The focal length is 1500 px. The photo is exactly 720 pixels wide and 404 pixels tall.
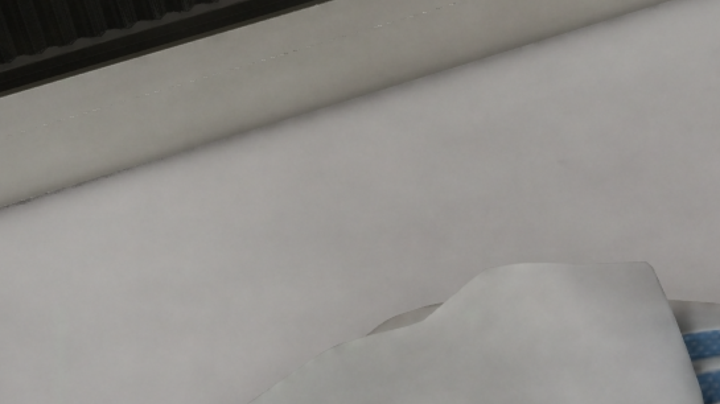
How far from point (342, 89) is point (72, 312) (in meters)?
0.146

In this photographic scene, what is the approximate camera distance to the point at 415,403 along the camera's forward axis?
0.389 m

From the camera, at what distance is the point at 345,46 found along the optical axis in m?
0.593

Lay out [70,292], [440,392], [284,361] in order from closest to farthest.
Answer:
[440,392] < [284,361] < [70,292]

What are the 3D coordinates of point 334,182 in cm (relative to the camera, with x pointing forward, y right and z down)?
(56.4, -0.9, -0.7)

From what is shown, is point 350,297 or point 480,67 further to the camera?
point 480,67

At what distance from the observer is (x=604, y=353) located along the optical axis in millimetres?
367

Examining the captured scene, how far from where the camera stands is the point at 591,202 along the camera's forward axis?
52.8 cm

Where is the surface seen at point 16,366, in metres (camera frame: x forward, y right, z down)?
(0.513, -0.116, 0.056)

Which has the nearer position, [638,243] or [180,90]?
[638,243]

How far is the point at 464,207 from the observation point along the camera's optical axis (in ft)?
1.767

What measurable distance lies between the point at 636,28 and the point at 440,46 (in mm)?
82

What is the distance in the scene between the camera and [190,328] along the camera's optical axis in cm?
51.2

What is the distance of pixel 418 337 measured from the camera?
0.401 metres

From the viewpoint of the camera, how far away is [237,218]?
1.829 ft

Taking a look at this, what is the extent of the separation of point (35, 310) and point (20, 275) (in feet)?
0.077

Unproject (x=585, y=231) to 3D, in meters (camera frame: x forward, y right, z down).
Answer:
(0.516, 0.078, 0.010)

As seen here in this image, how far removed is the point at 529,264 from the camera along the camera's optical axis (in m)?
0.394

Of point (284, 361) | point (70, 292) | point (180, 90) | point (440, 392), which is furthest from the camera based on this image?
point (180, 90)

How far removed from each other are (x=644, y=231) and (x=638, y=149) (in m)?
0.048

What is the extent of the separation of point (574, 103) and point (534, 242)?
0.084 m

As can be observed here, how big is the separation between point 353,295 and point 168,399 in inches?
2.84

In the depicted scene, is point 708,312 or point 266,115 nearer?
point 708,312
